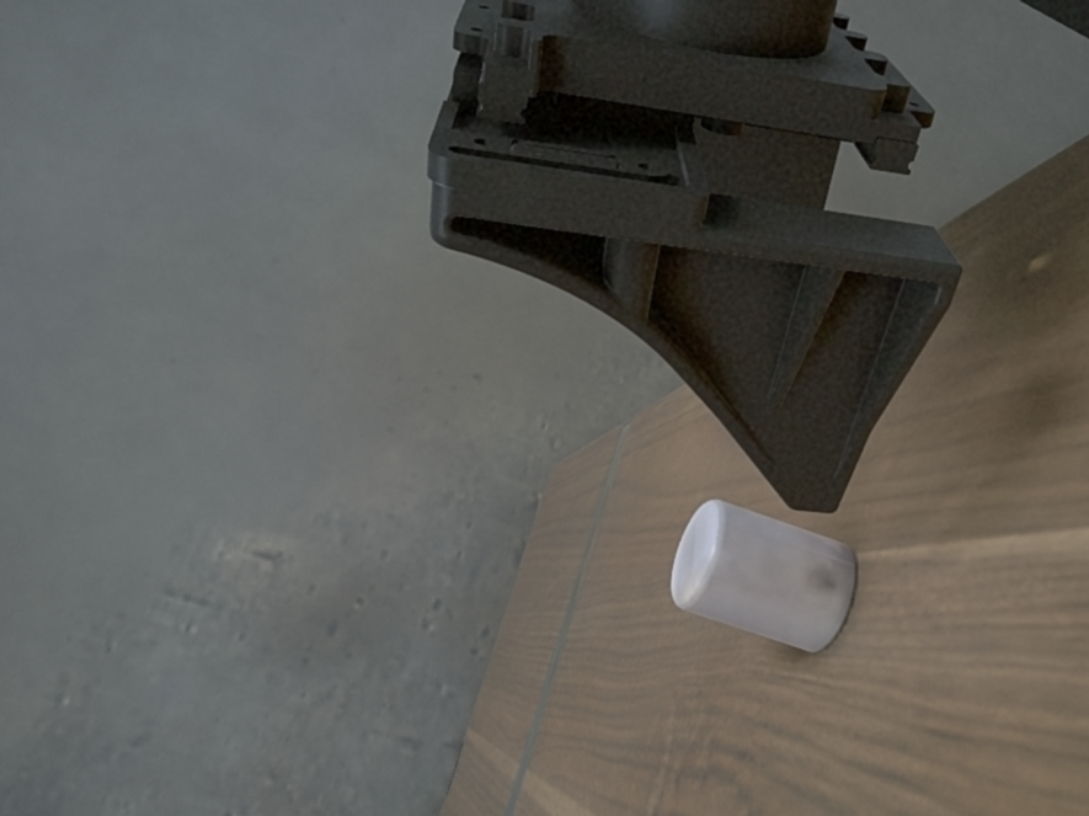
In this image, is the white bottle cap narrower than 2 cm?
A. No
B. Yes
Answer:
A
Compute the real length of the white bottle cap.
A. 10.1 cm
B. 19.2 cm
C. 5.3 cm
D. 2.7 cm
Answer:
C
